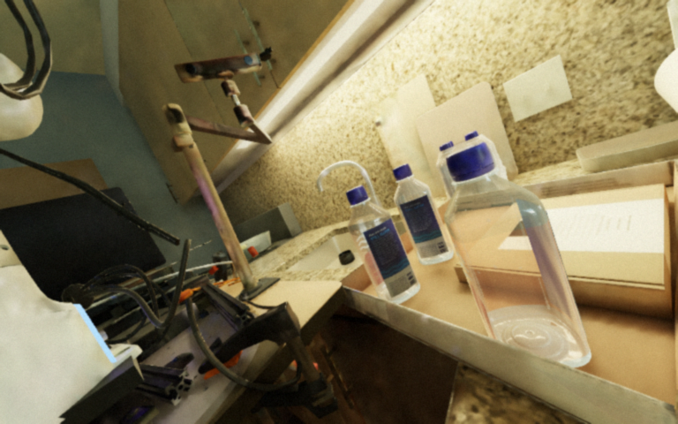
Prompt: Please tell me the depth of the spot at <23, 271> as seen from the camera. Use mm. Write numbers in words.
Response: two hundred seven millimetres

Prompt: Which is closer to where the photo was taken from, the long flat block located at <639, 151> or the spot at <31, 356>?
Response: the spot at <31, 356>

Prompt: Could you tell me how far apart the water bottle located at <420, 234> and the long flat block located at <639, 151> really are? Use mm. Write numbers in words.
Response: four hundred fifty-five millimetres

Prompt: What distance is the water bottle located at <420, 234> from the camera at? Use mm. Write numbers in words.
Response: three hundred sixty-two millimetres

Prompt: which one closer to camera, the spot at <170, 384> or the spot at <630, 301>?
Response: the spot at <630, 301>

